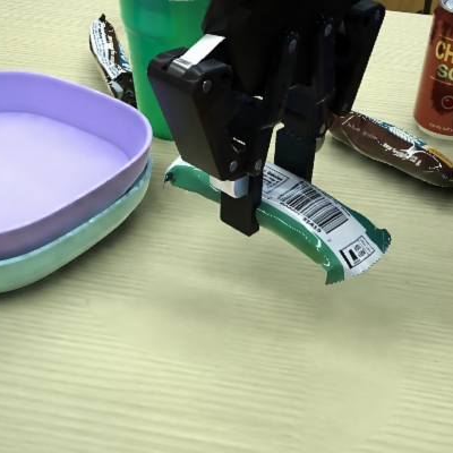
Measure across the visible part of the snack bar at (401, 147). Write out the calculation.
True size ≈ 2.8 cm
Endpoints: (394, 166), (408, 133)
Apparent size = √((408 - 394)² + (166 - 133)²) = 36 px
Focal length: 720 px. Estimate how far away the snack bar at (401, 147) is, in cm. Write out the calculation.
Depth = focal length · true size / apparent size = 720 · 2.8 / 36 = 56.0 cm
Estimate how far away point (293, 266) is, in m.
0.44
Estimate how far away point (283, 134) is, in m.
0.37
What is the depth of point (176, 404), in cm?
35.3
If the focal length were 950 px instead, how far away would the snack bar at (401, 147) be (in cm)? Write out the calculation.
Depth = focal length · true size / apparent size = 950 · 2.8 / 36 = 73.9 cm
